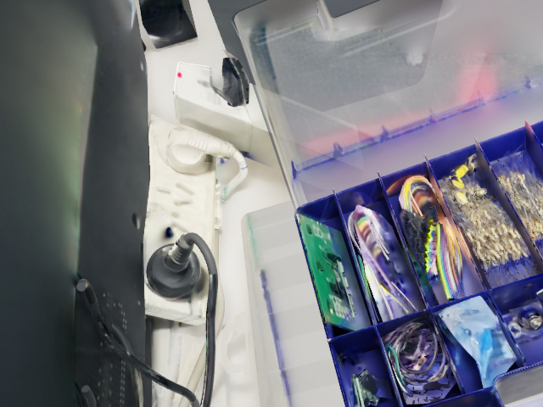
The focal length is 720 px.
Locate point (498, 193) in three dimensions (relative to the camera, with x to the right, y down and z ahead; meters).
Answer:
(0.140, -0.006, 0.441)

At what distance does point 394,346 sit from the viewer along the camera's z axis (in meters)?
0.390

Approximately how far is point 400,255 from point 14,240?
0.225 metres

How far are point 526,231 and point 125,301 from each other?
271 mm

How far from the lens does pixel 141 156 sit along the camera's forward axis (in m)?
0.613

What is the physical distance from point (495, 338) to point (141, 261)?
0.282m

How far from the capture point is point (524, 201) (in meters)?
0.437

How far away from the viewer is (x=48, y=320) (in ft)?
1.296

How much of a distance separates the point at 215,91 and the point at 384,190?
0.709ft

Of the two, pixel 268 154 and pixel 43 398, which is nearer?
pixel 43 398

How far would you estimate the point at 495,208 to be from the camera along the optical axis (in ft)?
1.428

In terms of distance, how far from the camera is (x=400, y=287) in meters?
0.428

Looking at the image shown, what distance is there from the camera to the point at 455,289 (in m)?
0.400

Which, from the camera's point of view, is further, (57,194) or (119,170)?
(119,170)

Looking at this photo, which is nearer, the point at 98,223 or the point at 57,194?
the point at 57,194

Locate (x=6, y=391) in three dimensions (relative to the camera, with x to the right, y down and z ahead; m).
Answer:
(-0.129, 0.091, 0.349)

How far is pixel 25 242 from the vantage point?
0.404 metres
